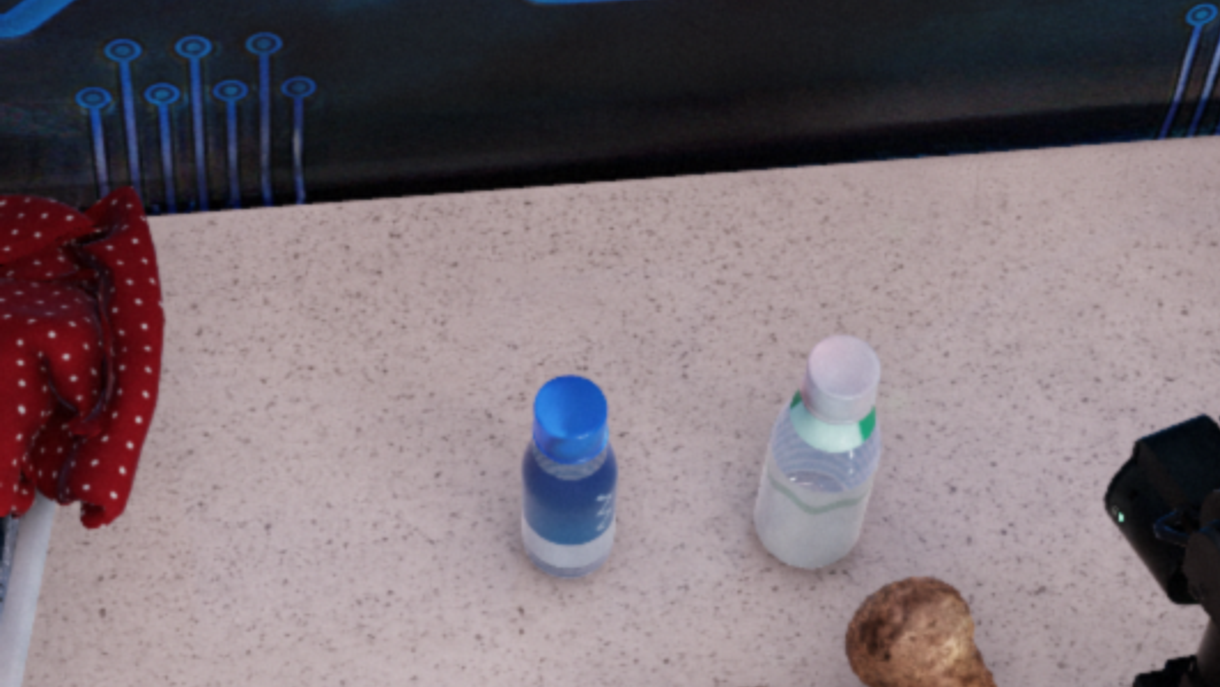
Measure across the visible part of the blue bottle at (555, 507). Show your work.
True size: about 4.7 cm
Opposite edges: (522, 507), (615, 507)
Apparent size = 615 - 522 = 93 px
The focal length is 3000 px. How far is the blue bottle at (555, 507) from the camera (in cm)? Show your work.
Depth = focal length * true size / apparent size = 3000 * 4.7 / 93 = 151.6 cm
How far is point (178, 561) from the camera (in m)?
1.55
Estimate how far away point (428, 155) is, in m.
1.70
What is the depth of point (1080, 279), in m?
1.70
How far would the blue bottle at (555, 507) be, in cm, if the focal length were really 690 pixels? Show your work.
Depth = focal length * true size / apparent size = 690 * 4.7 / 93 = 34.9 cm
